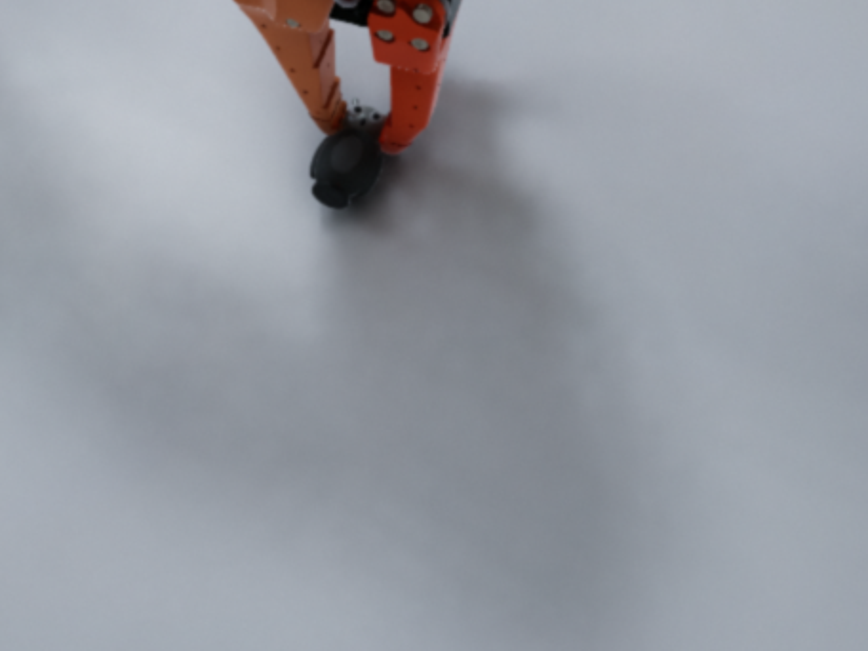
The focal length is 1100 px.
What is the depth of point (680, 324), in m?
0.35
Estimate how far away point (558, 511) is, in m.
0.33
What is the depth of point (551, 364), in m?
0.35
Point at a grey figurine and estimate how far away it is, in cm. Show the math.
Pixel: (337, 177)
Opposite edges: (327, 205), (375, 108)
Size in the image = √((375 − 327)² + (205 − 108)²) = 108 px
Real size ≈ 3.8 cm
Distance from the camera = focal length × real size / size in the image = 1100 × 3.8 / 108 = 38.7 cm
